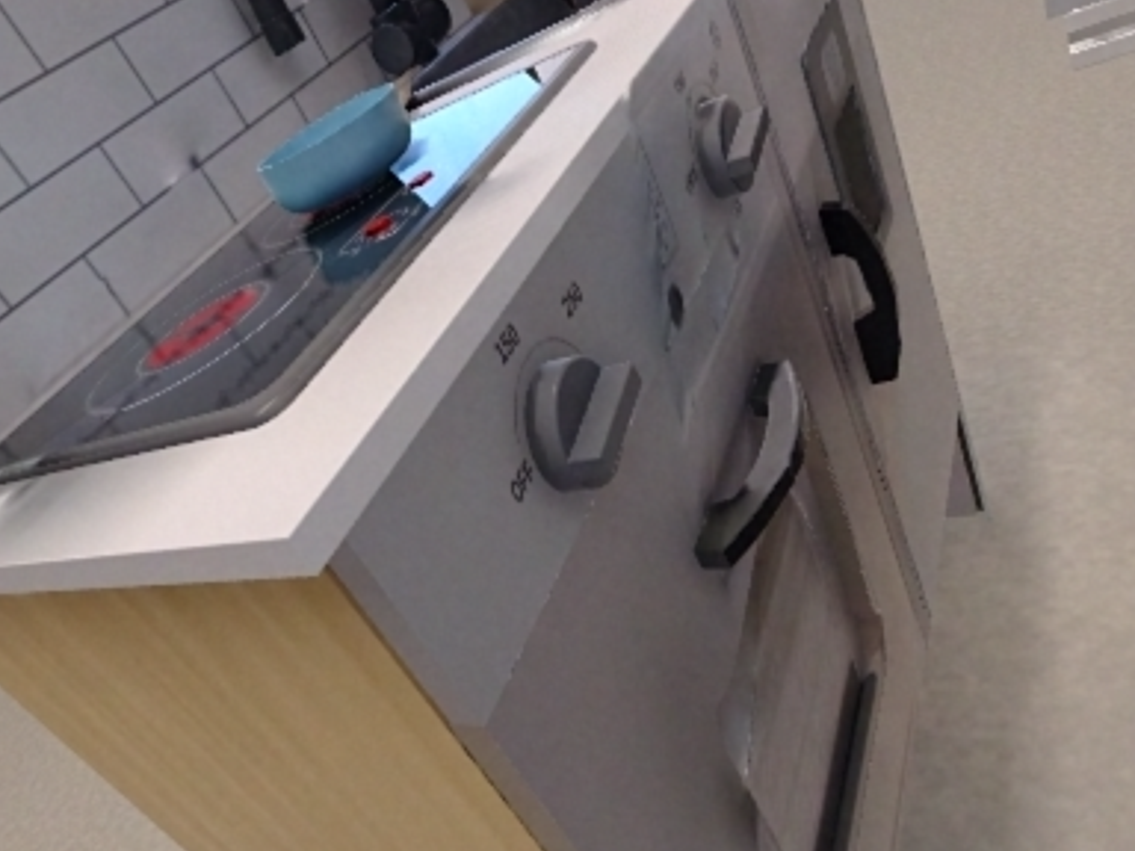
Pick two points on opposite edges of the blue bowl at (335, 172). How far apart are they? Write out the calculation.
True size ≈ 6.7 cm
Opposite edges: (274, 198), (404, 112)
Size in the image = √((404 − 274)² + (198 − 112)²) = 156 px
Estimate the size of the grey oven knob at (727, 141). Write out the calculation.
True size ≈ 4.0 cm
Opposite edges: (715, 194), (736, 104)
Size in the image = √((736 − 715)² + (194 − 104)²) = 92 px
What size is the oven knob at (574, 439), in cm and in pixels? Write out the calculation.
True size ≈ 4.1 cm
Opposite edges: (565, 492), (589, 357)
Size in the image = √((589 − 565)² + (492 − 357)²) = 137 px
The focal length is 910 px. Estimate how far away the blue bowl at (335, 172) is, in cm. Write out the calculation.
Distance = focal length × true size ÷ size in the image = 910 × 6.7 ÷ 156 = 39.1 cm
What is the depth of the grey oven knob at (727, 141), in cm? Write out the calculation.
Distance = focal length × true size ÷ size in the image = 910 × 4.0 ÷ 92 = 39.6 cm
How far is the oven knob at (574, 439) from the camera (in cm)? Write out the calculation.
Distance = focal length × true size ÷ size in the image = 910 × 4.1 ÷ 137 = 27.2 cm
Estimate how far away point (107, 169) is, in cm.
46.4
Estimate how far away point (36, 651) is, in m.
0.346
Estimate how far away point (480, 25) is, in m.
0.635
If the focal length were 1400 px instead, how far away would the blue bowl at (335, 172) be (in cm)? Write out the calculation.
Distance = focal length × true size ÷ size in the image = 1400 × 6.7 ÷ 156 = 60.1 cm
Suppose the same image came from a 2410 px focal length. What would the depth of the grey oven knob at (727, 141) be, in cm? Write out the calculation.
Distance = focal length × true size ÷ size in the image = 2410 × 4.0 ÷ 92 = 104.8 cm
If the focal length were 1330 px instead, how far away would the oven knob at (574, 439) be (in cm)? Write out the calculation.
Distance = focal length × true size ÷ size in the image = 1330 × 4.1 ÷ 137 = 39.8 cm
